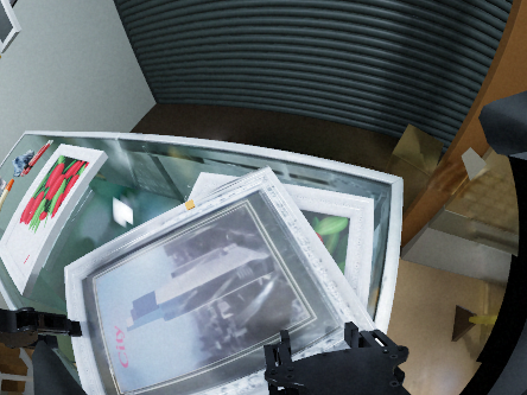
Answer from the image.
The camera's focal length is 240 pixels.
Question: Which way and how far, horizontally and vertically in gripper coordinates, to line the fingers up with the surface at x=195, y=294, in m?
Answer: 0.122 left; 0.018 up

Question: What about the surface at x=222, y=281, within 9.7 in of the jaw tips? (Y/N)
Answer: Y.

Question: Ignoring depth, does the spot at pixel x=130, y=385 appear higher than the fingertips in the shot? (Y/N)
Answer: N.

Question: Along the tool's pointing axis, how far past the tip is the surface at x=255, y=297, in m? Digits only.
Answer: 0.061

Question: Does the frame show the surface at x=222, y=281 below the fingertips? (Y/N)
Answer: N.

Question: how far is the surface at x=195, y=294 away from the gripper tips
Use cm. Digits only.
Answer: 14.1

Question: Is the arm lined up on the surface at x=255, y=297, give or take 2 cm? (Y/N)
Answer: N.

